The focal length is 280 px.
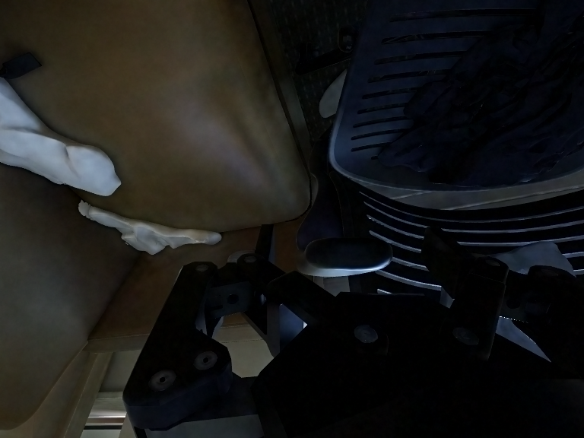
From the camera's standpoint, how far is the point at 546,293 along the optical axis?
0.349 feet

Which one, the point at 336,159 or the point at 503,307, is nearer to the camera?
the point at 503,307

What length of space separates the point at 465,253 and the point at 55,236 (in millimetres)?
735

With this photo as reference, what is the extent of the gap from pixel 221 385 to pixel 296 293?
3.2 cm

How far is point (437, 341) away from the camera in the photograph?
0.250 ft

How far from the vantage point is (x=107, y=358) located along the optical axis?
2.943 feet

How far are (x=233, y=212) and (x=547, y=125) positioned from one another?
0.576 meters

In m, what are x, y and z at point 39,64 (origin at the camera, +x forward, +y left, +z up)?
(0.405, 0.367, 0.225)

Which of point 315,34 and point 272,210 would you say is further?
point 315,34

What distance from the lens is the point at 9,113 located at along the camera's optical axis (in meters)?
0.430

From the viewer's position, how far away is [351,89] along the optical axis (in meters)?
0.407

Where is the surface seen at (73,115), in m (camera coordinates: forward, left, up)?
(0.474, 0.371, 0.176)

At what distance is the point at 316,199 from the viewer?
1.290 ft

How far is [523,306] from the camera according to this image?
0.111 metres

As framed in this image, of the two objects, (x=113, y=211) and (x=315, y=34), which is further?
(x=315, y=34)

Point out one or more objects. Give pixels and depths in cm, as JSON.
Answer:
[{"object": "white cloth", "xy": [51, 162], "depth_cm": 49.0}, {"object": "dark cloth", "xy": [513, 125], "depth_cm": 41.0}, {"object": "black office chair", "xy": [334, 224], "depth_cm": 36.5}]

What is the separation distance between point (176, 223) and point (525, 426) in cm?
75.3

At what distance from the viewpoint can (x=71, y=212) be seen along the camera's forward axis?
0.615 meters
